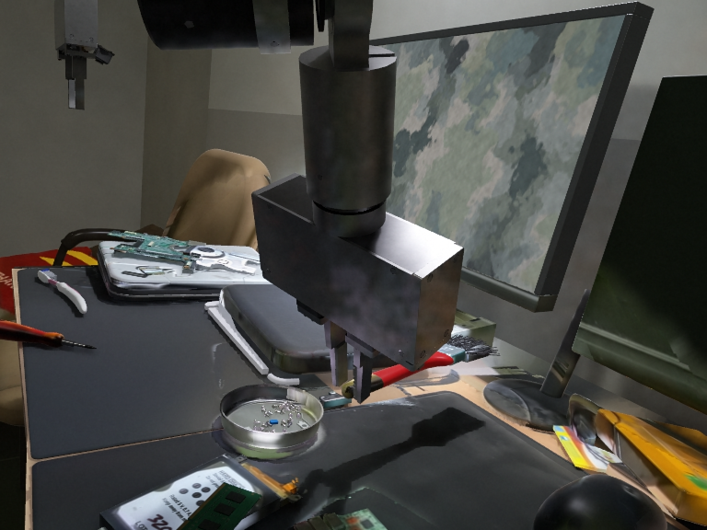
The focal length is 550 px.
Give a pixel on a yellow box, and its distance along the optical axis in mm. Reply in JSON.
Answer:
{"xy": [682, 483], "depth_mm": 411}

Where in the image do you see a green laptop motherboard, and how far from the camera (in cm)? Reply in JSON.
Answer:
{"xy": [153, 248], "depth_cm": 87.7}

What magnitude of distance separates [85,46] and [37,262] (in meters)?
1.318

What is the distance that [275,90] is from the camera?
4.619ft

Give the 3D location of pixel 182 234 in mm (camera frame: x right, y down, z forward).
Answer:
(-430, -78, 1381)

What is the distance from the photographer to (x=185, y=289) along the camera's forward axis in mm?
785

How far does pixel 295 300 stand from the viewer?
741 millimetres

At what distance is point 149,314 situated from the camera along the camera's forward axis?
0.726 m

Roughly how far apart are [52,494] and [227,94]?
4.865ft

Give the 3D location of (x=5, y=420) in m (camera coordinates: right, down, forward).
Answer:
(-0.661, 0.295, 1.043)

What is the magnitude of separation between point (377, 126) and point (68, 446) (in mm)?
343

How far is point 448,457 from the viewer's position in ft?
1.564

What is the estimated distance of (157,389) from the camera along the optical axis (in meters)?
0.530

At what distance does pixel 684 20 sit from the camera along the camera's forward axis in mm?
593

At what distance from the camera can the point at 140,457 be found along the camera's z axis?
0.422 meters

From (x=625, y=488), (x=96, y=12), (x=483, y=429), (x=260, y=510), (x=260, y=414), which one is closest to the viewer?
(x=260, y=510)

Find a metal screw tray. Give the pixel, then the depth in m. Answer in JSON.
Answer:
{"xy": [237, 406], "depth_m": 0.510}

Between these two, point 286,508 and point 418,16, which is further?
point 418,16

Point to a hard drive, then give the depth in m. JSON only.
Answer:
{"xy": [170, 505], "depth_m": 0.358}

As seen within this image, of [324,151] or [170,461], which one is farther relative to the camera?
[170,461]

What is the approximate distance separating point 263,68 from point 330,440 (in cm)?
121.4
